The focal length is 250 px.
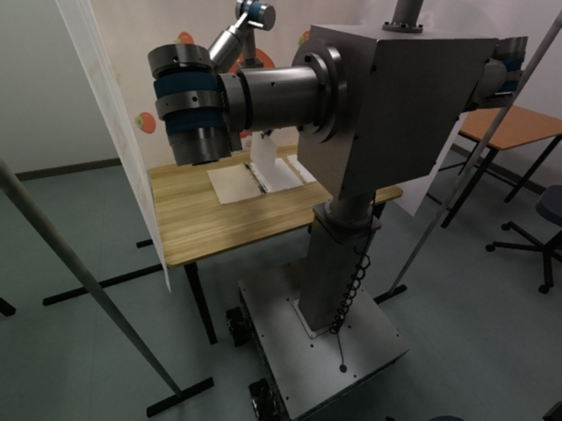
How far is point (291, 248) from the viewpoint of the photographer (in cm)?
179.9

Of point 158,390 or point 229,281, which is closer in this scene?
point 158,390

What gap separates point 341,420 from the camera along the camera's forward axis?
3.554 ft

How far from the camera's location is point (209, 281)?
1.567 metres

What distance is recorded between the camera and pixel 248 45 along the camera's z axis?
776 mm

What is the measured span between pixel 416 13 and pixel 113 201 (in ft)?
7.717

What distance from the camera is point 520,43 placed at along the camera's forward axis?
57.1 centimetres

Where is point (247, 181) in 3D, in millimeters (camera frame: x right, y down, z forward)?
(-149, -126, 1103)

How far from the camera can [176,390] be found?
1.017 meters

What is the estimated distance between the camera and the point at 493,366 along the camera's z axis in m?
1.276

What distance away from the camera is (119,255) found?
1.680m

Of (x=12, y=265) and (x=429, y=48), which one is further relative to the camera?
(x=12, y=265)

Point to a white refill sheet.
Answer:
(265, 153)

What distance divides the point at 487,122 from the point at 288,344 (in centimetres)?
205.9

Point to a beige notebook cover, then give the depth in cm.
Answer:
[231,186], 107.4 cm

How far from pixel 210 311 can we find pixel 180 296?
216mm

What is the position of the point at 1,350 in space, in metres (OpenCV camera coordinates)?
(-1.369, 0.685, 1.223)

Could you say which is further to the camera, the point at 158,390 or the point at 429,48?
the point at 158,390

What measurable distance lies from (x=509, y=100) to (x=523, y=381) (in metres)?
1.420
